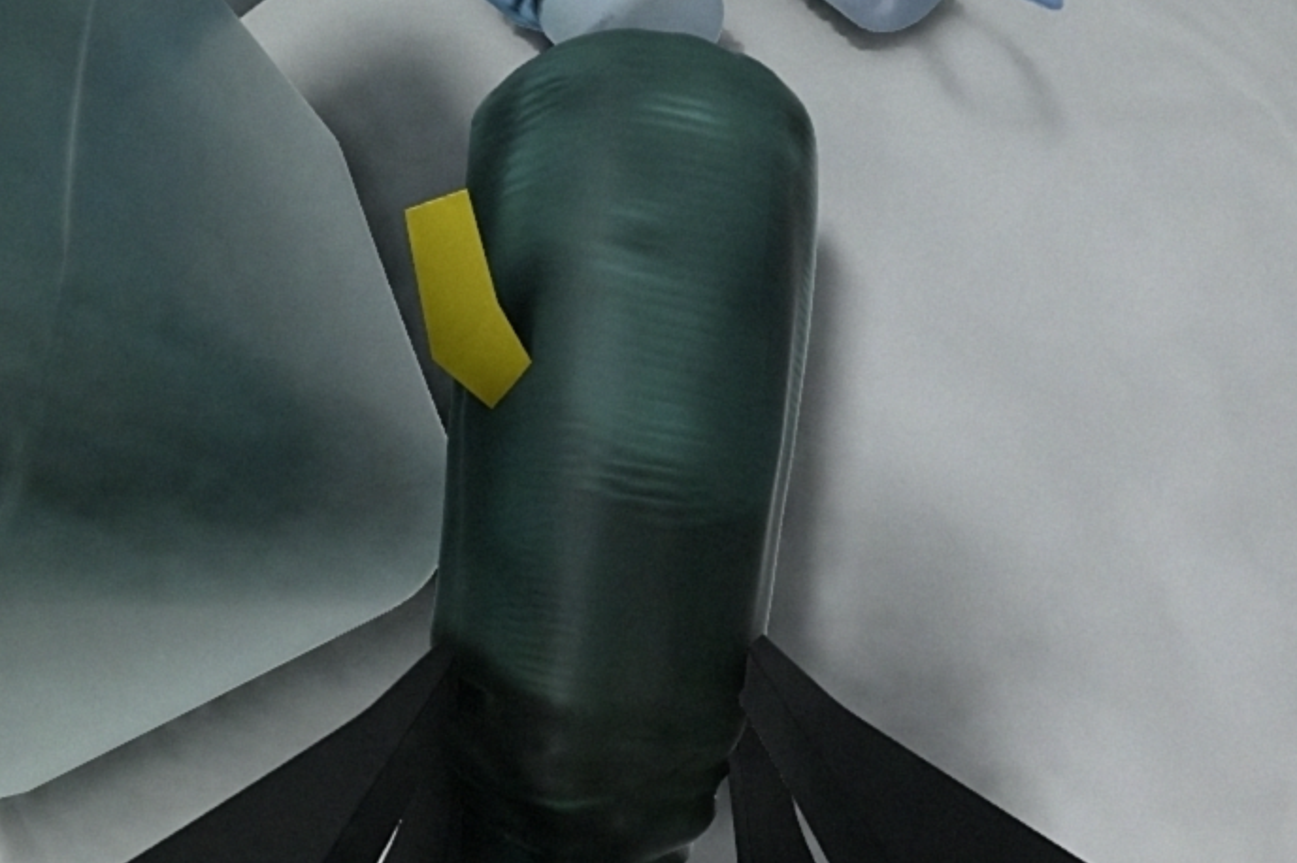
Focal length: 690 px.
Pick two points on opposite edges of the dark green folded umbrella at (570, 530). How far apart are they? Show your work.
Physical size ≈ 5.3 cm
Edge pixels: (441, 530), (780, 530)
Size in pixels = 780 − 441 = 339 px
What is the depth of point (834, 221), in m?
0.16
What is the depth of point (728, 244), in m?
0.09
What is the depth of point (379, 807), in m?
0.07
